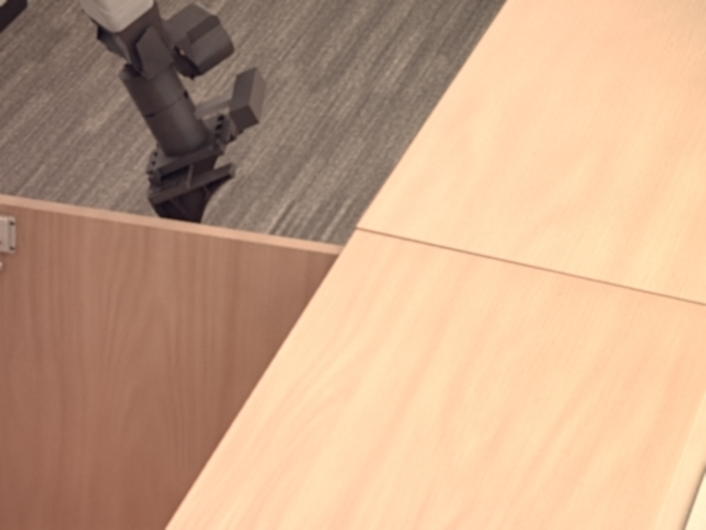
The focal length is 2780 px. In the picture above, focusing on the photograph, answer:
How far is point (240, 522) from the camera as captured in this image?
8.189 ft

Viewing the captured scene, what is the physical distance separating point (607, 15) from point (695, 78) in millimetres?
185

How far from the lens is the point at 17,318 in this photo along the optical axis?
3065 mm

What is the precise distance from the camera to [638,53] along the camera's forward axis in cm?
335.5

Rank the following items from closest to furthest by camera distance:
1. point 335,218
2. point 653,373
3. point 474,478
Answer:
1. point 474,478
2. point 653,373
3. point 335,218

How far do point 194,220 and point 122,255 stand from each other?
88 millimetres

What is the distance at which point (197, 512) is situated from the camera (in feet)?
8.218

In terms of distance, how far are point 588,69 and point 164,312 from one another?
631 millimetres

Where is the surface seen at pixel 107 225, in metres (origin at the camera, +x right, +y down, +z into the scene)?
(-0.264, -0.042, 2.983)

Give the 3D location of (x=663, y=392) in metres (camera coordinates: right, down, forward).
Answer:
(0.304, 0.125, 2.723)

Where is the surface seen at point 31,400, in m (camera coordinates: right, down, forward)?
(-0.360, 0.152, 3.117)

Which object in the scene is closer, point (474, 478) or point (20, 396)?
point (474, 478)

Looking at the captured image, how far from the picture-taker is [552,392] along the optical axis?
271.0 centimetres

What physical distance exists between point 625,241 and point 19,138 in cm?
214.0

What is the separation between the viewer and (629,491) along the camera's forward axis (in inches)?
101.39

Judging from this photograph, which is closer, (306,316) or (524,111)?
(306,316)

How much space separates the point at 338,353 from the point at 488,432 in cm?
18.9

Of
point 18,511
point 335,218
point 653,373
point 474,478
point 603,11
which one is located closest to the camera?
point 474,478

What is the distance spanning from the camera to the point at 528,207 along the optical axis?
9.895 ft

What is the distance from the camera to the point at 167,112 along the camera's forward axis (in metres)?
2.974

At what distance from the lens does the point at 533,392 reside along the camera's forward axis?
2.708 metres

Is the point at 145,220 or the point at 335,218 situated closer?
the point at 145,220

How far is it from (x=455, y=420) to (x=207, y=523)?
294 millimetres
